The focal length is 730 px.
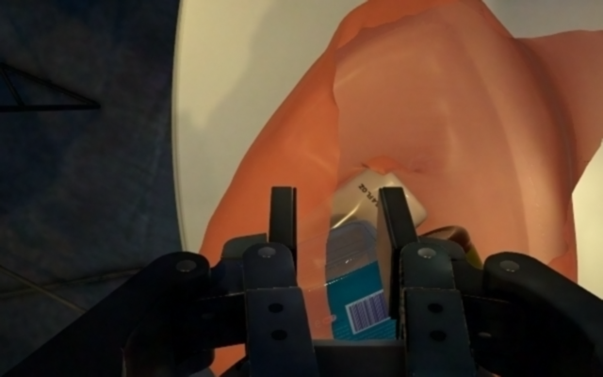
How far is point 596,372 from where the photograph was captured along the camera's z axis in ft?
0.445

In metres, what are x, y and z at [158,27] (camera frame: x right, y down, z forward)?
(-0.287, -0.323, 1.460)

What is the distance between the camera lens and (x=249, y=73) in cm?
40.5

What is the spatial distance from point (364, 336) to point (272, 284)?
208mm

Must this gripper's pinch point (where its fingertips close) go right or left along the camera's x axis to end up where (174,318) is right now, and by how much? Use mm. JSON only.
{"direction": "left", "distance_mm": 39}

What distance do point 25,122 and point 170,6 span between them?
0.380 metres

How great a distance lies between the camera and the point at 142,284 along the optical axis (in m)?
0.159

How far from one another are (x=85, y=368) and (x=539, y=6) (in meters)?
0.343

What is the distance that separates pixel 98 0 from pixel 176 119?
45.48 inches

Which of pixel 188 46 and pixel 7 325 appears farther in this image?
pixel 7 325

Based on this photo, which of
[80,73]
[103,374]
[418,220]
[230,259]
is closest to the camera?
[103,374]

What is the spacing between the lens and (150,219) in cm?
149.4

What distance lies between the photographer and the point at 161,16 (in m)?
1.458

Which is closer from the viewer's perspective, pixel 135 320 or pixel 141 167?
pixel 135 320

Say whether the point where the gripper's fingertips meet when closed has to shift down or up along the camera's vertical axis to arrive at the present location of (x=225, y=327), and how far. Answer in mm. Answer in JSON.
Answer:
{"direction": "down", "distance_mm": 24}

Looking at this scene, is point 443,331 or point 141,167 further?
point 141,167

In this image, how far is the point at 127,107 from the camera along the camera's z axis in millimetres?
1476

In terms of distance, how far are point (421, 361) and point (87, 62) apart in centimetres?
144.6

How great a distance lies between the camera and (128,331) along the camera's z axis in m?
0.144

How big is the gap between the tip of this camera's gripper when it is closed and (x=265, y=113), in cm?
19.9

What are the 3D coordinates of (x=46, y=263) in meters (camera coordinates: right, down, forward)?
(-0.529, 0.156, 1.508)

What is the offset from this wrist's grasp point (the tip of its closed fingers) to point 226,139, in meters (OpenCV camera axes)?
(-0.053, -0.037, 0.191)

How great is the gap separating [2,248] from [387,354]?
1.512 meters

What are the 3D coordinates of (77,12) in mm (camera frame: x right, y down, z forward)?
(-451, -354, 1462)

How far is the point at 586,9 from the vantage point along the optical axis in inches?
15.72

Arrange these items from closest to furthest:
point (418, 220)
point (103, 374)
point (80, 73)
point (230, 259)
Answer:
point (103, 374)
point (230, 259)
point (418, 220)
point (80, 73)

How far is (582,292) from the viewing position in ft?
0.511
